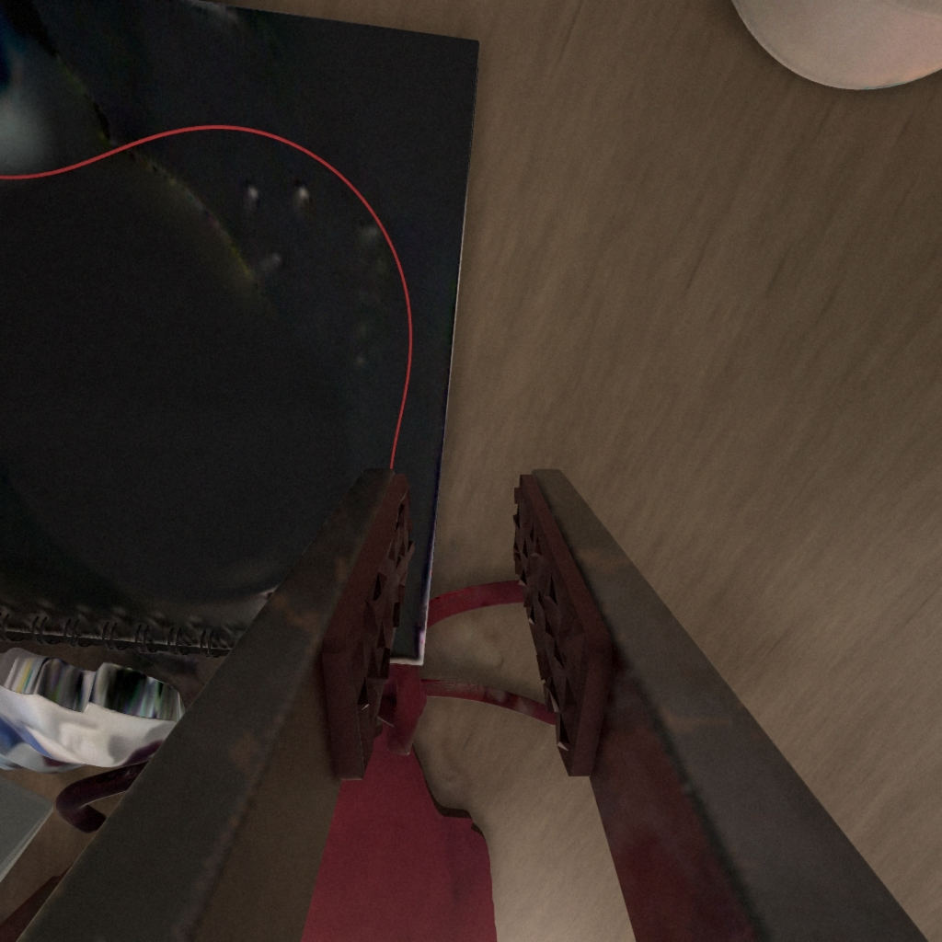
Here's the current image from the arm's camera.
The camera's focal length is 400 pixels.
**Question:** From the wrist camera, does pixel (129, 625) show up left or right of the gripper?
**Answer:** left

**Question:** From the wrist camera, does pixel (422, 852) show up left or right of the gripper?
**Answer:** left

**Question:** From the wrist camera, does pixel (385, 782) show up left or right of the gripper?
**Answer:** left

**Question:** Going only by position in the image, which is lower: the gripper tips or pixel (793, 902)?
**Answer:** In the image, pixel (793, 902) appears lower than the gripper tips.

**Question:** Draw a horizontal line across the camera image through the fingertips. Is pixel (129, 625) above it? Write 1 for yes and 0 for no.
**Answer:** 0.

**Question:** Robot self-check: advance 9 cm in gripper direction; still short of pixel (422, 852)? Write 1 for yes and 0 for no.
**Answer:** 0

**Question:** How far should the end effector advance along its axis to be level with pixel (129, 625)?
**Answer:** Estimated 5.6 cm.

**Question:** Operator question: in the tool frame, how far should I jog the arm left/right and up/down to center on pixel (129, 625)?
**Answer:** The in-plane displacement from the gripper axis to pixel (129, 625) amounts to 12.1 cm left and 7.0 cm down.

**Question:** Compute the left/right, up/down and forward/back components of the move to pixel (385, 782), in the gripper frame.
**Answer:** Go 3.4 cm left, 15.2 cm down and 5.2 cm forward.

